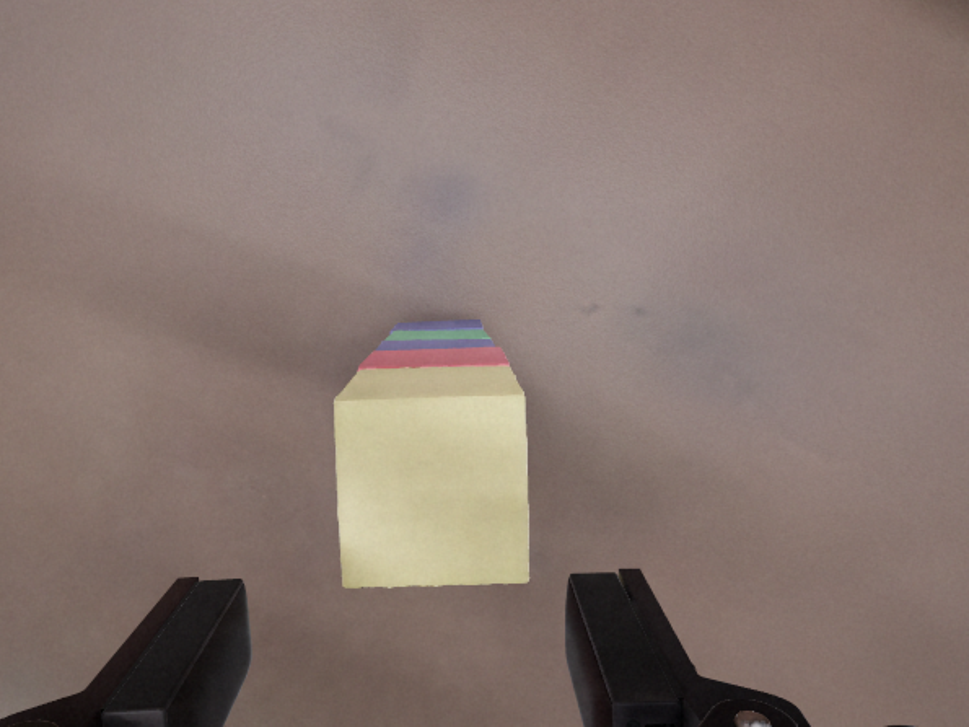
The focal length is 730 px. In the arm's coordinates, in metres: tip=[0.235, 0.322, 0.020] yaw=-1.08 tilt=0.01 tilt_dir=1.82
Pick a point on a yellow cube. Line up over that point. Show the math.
Yellow cube: at (448, 514)
Where the gripper would land: (421, 506)
Error right in the image: about 0.009 m
Error up in the image: about -0.002 m
Image right, in the arm's axes = (cos(yaw), sin(yaw)) = (cos(-1.08), sin(-1.08)) = (0.471, -0.882)
Image up, in the arm's axes = (-sin(yaw), cos(yaw)) = (0.882, 0.471)
Move = error right * image right + error up * image up = 0.009 * (0.471, -0.882) + (-0.002) * (0.882, 0.471) = (0.002, -0.009) m
Target = tip + move = (0.235, 0.322) + (0.002, -0.009) = (0.237, 0.313) m
Distance to move = sqrt(0.002^2 + (-0.009)^2) = 0.009 m
Lined up before the move (within 0.02 m)? 0.009 < 0.02, so yes
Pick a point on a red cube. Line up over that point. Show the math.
Red cube: at (473, 356)
Where the gripper would land: (421, 506)
Error right in the image: about 0.019 m
Error up in the image: about 0.036 m
Image right, in the arm's axes = (cos(yaw), sin(yaw)) = (cos(-1.08), sin(-1.08)) = (0.471, -0.882)
Image up, in the arm's axes = (-sin(yaw), cos(yaw)) = (0.882, 0.471)
Move = error right * image right + error up * image up = 0.019 * (0.471, -0.882) + 0.036 * (0.882, 0.471) = (0.041, 0.000) m
Target = tip + move = (0.235, 0.322) + (0.041, 0.000) = (0.276, 0.322) m
Distance to move = sqrt(0.041^2 + 0.000^2) = 0.041 m
Lined up before the move (within 0.02 m)? 0.041 >= 0.02, so no
